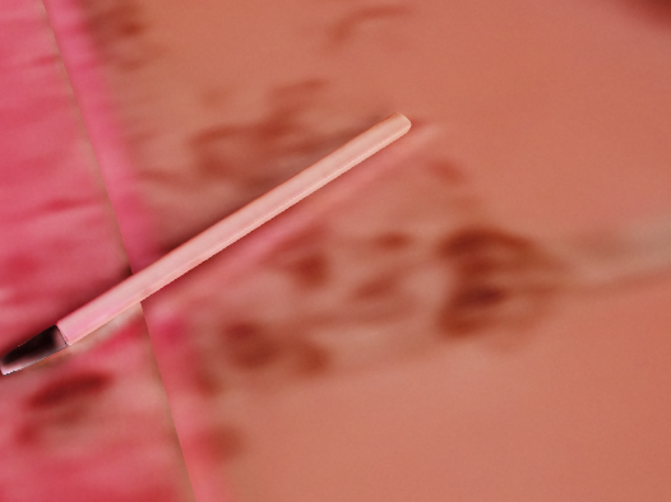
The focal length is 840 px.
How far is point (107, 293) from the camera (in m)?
0.252
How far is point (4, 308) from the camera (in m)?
0.261
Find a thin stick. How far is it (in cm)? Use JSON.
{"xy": [144, 282], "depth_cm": 25.4}
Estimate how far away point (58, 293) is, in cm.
26.3
